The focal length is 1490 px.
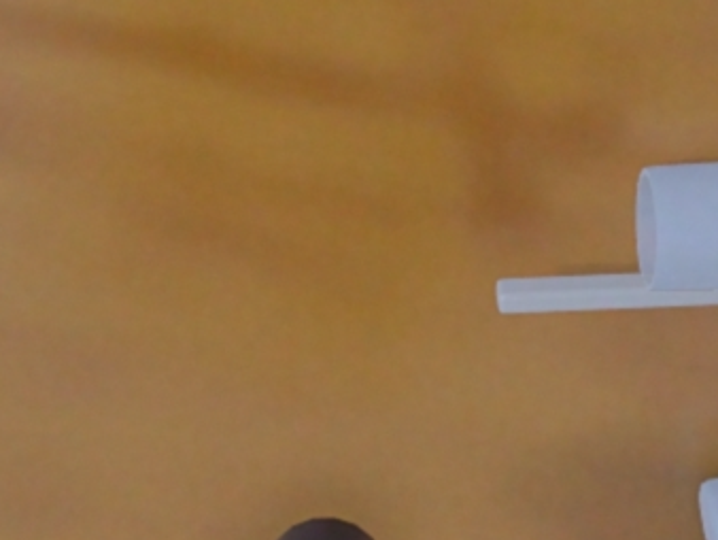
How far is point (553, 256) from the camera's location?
0.423ft

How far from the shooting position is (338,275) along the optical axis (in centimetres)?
13.0

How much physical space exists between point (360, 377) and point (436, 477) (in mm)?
13

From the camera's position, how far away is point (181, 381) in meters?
0.14

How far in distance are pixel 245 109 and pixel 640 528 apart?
56 millimetres

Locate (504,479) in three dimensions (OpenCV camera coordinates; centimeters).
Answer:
(1.4, 2.0, 14.0)

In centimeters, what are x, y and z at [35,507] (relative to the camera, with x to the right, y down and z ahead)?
(-3.1, 2.3, 14.1)

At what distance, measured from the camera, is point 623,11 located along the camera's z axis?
0.12 metres

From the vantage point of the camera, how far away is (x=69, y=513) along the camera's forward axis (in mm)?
142

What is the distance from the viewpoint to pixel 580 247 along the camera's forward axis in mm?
128

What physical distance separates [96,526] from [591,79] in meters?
0.06

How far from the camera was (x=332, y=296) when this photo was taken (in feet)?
0.43

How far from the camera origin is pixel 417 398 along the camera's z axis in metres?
0.14

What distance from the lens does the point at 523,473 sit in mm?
139

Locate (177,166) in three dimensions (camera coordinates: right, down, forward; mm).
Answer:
(-15, -9, 125)

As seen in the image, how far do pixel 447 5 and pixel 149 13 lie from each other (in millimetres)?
24
